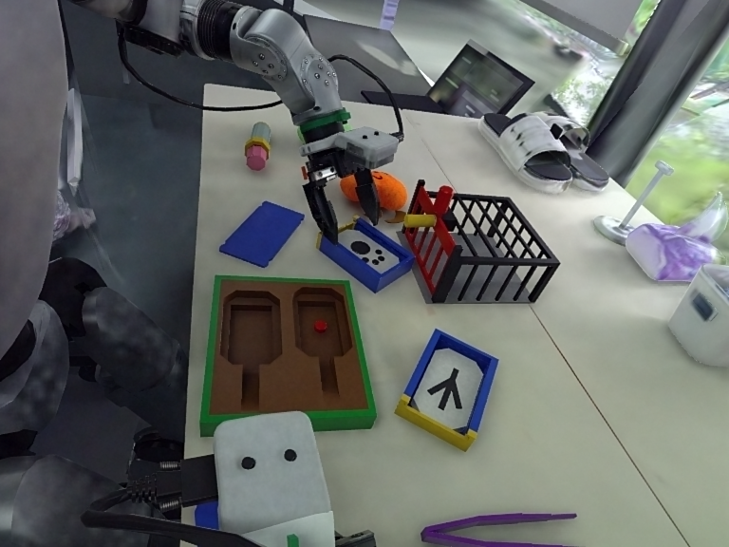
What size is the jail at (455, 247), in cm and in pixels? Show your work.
Real size ≈ 20.5 cm
Opposite edges: (397, 236), (557, 268)
Apparent size = √((557 - 397)² + (268 - 236)²) = 163 px
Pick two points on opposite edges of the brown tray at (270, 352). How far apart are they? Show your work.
Real size ≈ 13.9 cm
Opposite edges: (206, 356), (363, 348)
Apparent size = √((363 - 206)² + (356 - 348)²) = 157 px
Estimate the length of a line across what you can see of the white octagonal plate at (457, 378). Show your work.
Real size ≈ 5.2 cm
Opposite edges: (423, 376), (474, 400)
Apparent size = √((474 - 423)² + (400 - 376)²) = 56 px
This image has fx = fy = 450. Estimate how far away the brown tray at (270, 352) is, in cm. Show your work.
Depth = focal length · real size / apparent size = 450 · 13.9 / 157 = 39.8 cm
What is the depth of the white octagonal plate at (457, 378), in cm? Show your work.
Depth = focal length · real size / apparent size = 450 · 5.2 / 56 = 41.8 cm
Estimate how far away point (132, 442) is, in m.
1.128
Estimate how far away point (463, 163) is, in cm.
83.4
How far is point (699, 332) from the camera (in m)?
0.541
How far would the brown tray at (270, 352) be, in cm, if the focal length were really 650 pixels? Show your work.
Depth = focal length · real size / apparent size = 650 · 13.9 / 157 = 57.5 cm
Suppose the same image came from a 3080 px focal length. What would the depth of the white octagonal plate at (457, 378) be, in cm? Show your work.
Depth = focal length · real size / apparent size = 3080 · 5.2 / 56 = 286.0 cm
